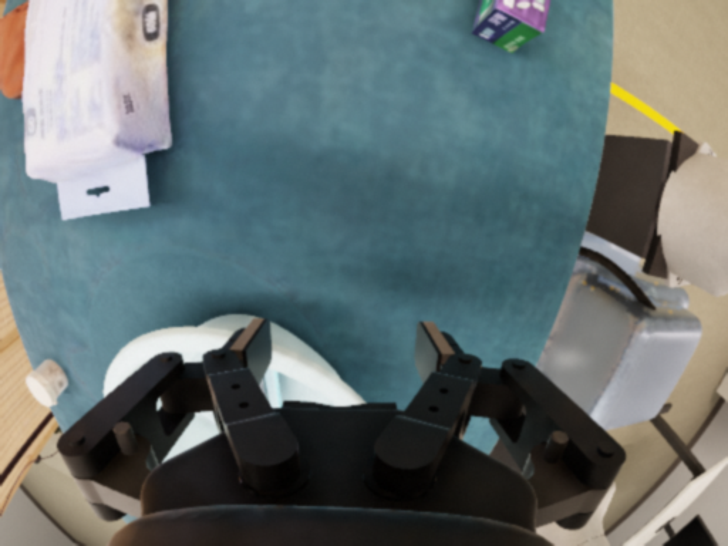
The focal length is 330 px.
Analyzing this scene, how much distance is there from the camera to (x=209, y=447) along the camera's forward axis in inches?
2.42

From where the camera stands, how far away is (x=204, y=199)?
0.244 meters

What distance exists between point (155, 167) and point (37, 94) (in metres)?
0.127

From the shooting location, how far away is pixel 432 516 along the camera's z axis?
0.083ft

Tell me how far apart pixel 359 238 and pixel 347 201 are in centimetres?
3.1

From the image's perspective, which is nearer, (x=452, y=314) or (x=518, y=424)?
(x=518, y=424)

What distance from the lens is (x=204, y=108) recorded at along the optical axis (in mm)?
217

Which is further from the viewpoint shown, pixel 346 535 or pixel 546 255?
pixel 546 255

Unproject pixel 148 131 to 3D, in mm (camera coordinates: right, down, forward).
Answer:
(-159, -104, 193)

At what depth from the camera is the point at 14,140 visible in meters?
0.197

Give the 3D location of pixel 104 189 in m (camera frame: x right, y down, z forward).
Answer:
(-0.239, -0.077, 0.233)

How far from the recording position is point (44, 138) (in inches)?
5.75

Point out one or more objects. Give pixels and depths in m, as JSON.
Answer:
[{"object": "light purple tissue pack", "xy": [88, 46], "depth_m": 0.127}, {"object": "white round jar", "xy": [50, 371], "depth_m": 0.286}]

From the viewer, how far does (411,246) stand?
0.267 m

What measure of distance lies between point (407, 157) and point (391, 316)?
136 mm

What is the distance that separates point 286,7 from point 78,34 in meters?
0.157

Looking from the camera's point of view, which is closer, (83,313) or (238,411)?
(238,411)

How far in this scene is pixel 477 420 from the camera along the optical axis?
34.9cm
